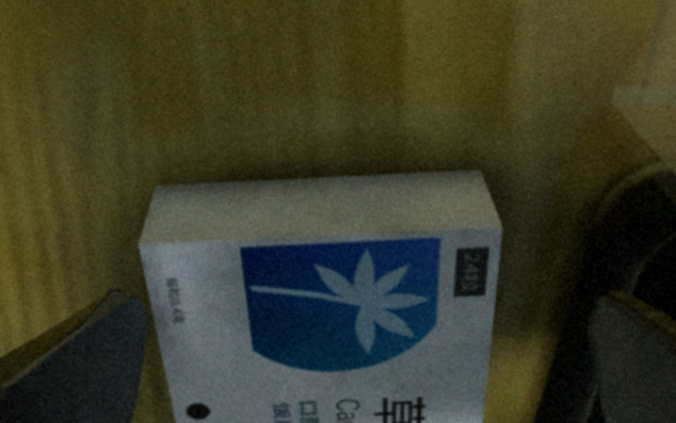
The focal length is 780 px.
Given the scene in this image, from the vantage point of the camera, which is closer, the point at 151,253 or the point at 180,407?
the point at 151,253

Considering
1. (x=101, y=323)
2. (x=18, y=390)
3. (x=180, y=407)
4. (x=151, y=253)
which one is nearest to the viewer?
(x=18, y=390)

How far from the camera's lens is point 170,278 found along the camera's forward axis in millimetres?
162

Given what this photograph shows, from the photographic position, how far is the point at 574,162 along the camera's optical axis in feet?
0.582

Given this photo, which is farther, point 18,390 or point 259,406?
point 259,406

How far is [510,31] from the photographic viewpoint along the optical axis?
0.523ft

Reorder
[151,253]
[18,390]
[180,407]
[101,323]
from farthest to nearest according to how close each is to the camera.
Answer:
1. [180,407]
2. [151,253]
3. [101,323]
4. [18,390]

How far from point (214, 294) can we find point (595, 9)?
0.098 meters

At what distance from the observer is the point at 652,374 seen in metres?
0.117

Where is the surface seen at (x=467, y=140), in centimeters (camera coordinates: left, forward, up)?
(-2.9, 17.3, 1.6)

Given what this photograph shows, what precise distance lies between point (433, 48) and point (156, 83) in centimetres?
5.9

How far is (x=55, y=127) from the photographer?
0.167m

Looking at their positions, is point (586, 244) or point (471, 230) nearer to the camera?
point (471, 230)

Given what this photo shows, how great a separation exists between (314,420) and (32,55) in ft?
0.343

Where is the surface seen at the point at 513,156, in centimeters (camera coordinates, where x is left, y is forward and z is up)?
(-4.0, 17.6, 1.2)

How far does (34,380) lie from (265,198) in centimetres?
7.7

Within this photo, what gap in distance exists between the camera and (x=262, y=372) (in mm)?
178

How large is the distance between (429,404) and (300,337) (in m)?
0.038

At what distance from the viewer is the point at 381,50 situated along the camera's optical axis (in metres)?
0.160

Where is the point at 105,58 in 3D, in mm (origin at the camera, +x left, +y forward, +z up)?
(48, 159, 32)

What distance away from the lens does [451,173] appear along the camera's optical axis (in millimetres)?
176

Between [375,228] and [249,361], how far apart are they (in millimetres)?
45

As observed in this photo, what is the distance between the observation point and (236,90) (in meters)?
0.164
